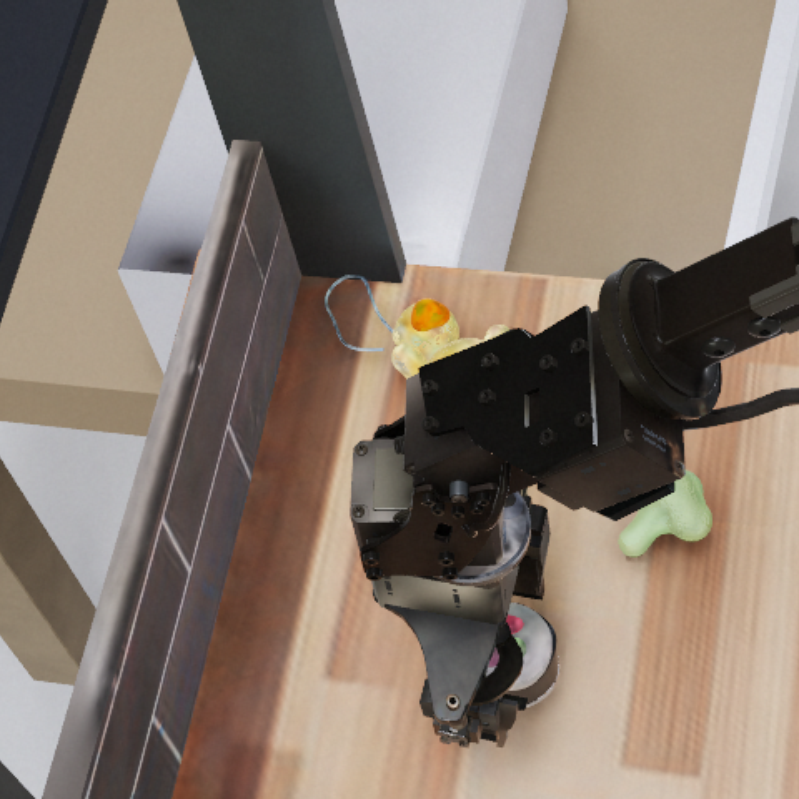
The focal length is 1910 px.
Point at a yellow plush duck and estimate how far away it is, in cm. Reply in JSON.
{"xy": [428, 327], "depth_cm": 80.9}
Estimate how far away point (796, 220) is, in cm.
49.8
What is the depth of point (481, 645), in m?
0.65
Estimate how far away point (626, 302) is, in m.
0.51
